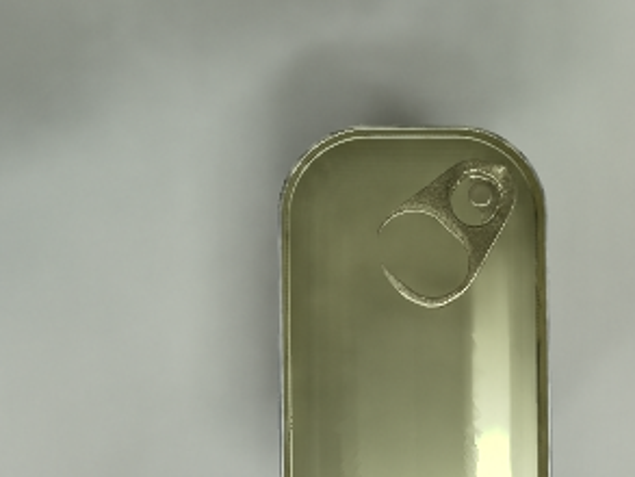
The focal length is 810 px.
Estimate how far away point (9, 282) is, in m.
0.210
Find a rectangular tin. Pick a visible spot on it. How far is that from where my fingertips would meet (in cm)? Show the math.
Where the fingertips would meet: at (324, 418), depth ≈ 10.9 cm
Rectangular tin: at (360, 378), depth ≈ 16.8 cm
Forward = object depth - fingertip depth = 16.8 - 10.9 = 5.9 cm
Right of the fingertips ≈ 0.1 cm
Down from the fingertips ≈ 0.4 cm
Total distance = sqrt(forward^2 + right^2 + down^2) = sqrt(5.9^2 + 0.1^2 + 0.4^2) = 5.9 cm
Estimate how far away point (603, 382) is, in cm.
22.0
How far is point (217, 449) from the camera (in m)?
0.213
